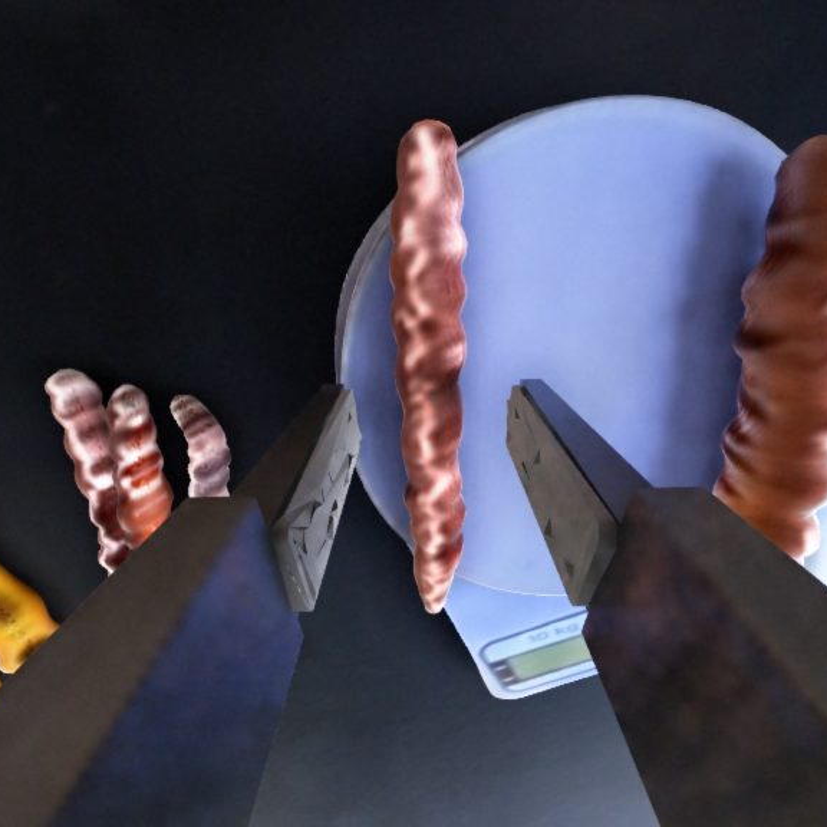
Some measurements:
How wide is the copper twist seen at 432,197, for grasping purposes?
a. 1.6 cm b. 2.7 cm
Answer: a.
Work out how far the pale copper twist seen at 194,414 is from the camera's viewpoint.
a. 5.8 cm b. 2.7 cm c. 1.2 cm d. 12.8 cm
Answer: d.
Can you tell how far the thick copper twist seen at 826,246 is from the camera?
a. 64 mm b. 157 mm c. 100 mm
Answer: a.
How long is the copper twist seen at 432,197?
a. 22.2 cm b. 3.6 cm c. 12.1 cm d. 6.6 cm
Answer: c.
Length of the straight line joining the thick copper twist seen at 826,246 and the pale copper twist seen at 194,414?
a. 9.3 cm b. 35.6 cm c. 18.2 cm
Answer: c.
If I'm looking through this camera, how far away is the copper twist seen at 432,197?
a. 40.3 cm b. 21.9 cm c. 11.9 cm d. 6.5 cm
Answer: d.
